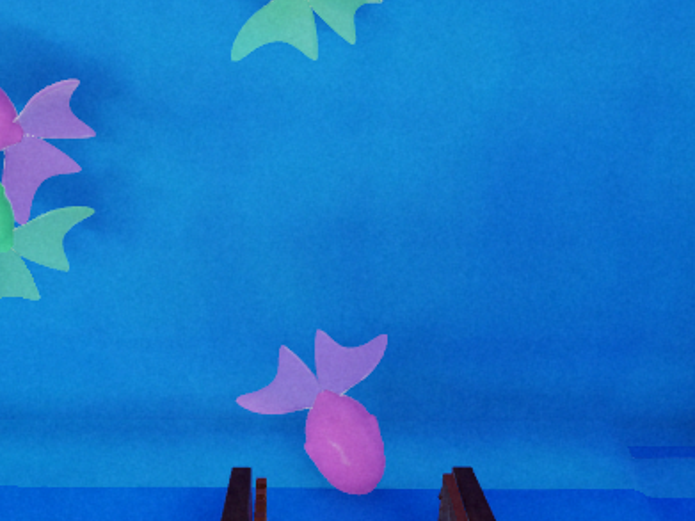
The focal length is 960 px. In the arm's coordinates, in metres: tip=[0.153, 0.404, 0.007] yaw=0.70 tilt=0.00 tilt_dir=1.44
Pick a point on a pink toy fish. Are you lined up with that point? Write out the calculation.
Pink toy fish: pixel (349, 441)
Spot straight below the gripper: (342, 446)
Offset right in the image ≈ 0.002 m
Offset up in the image ≈ 0.001 m
Image right, in the arm's axes = (cos(yaw), sin(yaw)) = (cos(0.70), sin(0.70)) = (0.765, 0.644)
Image up, in the arm's axes = (-sin(yaw), cos(yaw)) = (-0.644, 0.765)
Move = offset right × image right + offset up × image up = 0.002 × (0.765, 0.644) + 0.001 × (-0.644, 0.765) = (0.001, 0.002) m
New position = tip + move = (0.153, 0.404) + (0.001, 0.002) = (0.154, 0.406) m
Length of the move = √(0.001² + 0.002²) = 0.002 m
Lined up (within 0.02 m)? 0.002 < 0.02, so yes
